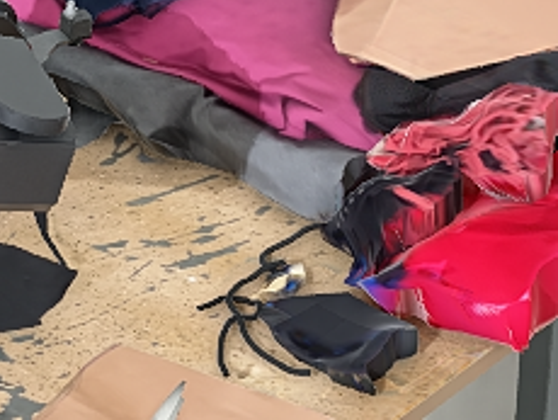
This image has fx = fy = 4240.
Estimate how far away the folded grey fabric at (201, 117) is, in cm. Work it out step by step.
Physical size ≈ 7.5 cm
Edge pixels: (183, 159), (212, 92)
Apparent size = sqrt((212 - 183)^2 + (159 - 92)^2) = 73 px
Distance = focal length * physical size / apparent size = 4240 * 7.5 / 73 = 435.6 cm
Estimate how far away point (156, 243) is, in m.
4.202
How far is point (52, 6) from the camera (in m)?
4.438
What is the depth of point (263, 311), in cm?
408.0
